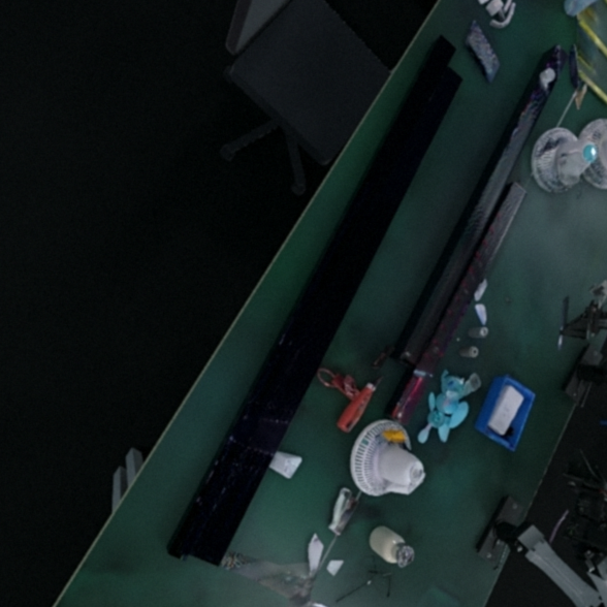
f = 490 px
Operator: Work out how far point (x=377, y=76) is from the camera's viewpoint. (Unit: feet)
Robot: 6 ft
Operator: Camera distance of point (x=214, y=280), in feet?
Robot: 7 ft
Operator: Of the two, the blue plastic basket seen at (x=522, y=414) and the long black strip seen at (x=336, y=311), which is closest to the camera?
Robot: The long black strip
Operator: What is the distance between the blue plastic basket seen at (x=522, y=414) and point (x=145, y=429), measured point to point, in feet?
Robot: 5 ft
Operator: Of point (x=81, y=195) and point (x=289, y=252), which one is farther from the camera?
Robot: Point (x=81, y=195)
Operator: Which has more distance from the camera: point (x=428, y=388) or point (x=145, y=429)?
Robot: Point (x=145, y=429)
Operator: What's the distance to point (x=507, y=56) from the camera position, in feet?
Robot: 6 ft
